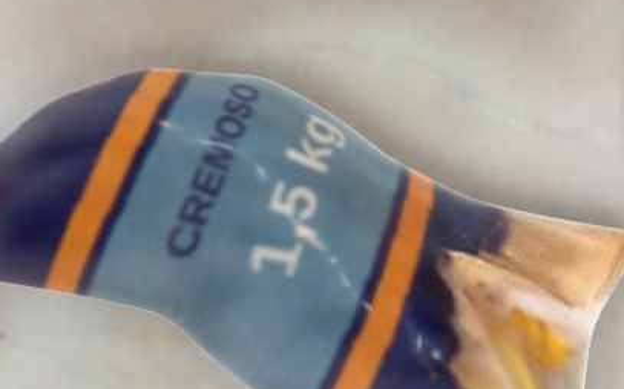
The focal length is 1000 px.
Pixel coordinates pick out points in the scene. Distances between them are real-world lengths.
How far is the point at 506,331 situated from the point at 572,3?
7.6cm

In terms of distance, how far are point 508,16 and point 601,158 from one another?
39 millimetres

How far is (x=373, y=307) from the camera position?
0.585ft

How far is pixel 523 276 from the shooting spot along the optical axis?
19.6 cm

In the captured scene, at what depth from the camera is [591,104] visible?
224mm

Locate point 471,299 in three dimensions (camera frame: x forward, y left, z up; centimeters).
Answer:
(18.7, -3.0, -2.0)

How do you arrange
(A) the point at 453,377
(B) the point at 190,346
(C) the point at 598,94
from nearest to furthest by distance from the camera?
(A) the point at 453,377 < (C) the point at 598,94 < (B) the point at 190,346

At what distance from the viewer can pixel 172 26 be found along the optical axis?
226 mm

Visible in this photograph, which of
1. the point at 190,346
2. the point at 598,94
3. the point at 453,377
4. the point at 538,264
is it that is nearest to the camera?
the point at 453,377

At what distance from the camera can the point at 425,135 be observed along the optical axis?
0.751 ft

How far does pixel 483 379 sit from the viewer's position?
0.583ft

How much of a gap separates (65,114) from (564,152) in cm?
11.1

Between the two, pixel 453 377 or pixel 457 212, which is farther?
pixel 457 212

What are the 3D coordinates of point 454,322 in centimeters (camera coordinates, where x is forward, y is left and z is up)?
(18.1, -2.6, -2.3)

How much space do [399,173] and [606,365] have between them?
79 mm

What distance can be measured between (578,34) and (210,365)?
0.119 m

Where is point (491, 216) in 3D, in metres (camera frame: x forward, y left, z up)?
(0.208, -0.037, -0.005)

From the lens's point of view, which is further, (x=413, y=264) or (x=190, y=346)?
(x=190, y=346)

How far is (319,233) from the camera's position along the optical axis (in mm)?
184

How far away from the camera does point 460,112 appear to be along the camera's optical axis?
227 millimetres

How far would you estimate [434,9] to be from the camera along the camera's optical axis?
8.67 inches

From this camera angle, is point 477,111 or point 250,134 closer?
point 250,134
